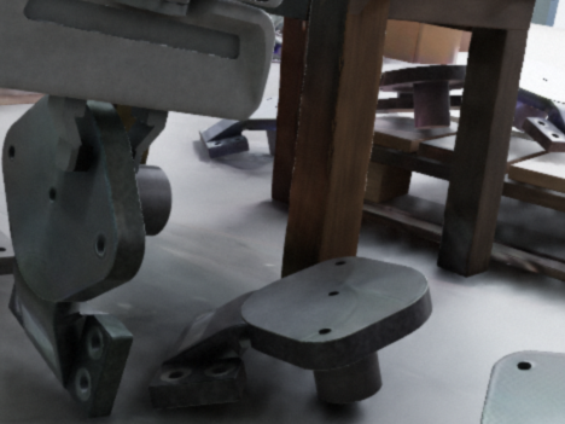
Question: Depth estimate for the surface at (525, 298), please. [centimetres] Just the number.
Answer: 92.2

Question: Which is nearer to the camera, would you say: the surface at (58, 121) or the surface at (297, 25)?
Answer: surface at (58, 121)

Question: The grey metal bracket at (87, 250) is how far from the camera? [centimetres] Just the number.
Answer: 52.1

